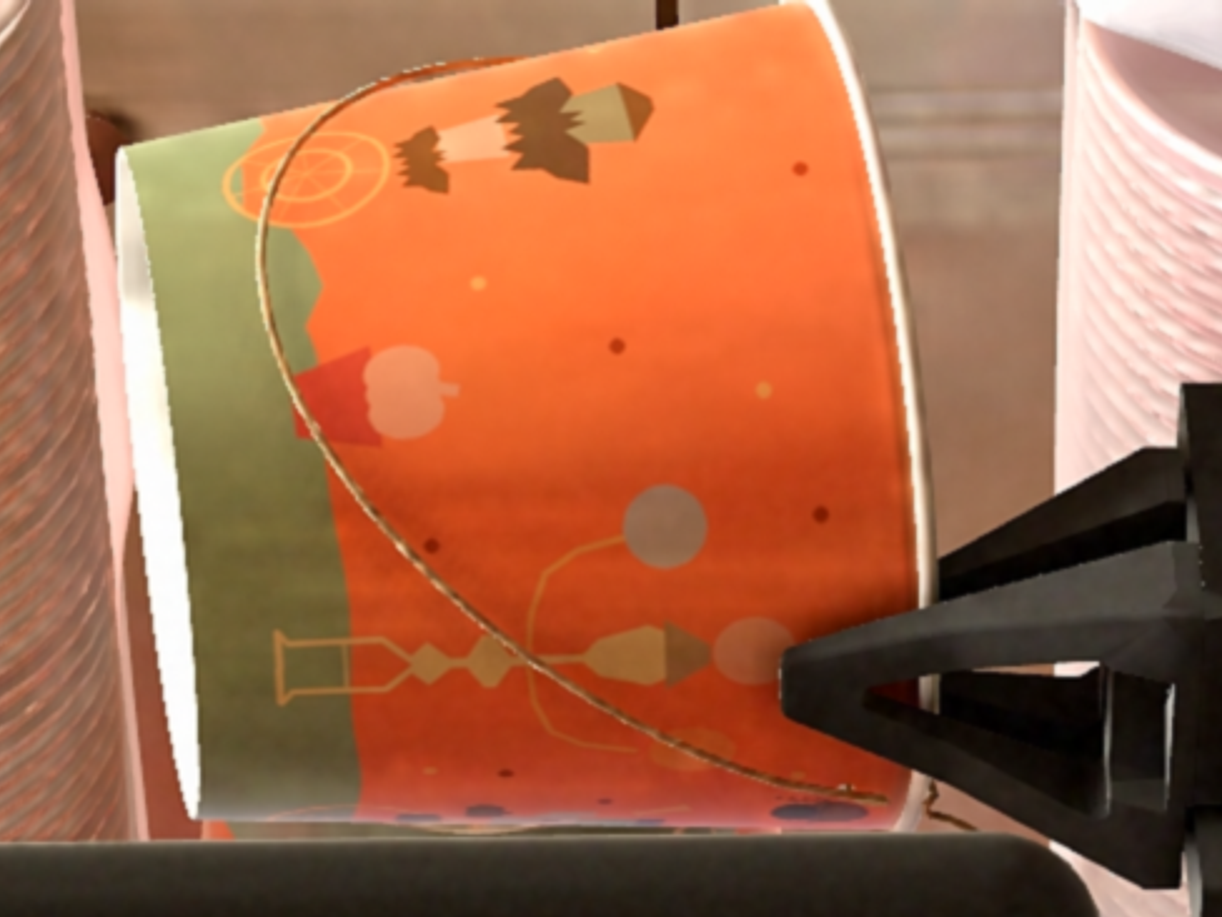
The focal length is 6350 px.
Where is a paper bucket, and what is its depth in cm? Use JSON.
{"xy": [662, 447], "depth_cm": 114.7}
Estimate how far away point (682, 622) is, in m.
1.157
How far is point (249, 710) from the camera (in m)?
1.169
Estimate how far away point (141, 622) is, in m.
1.679
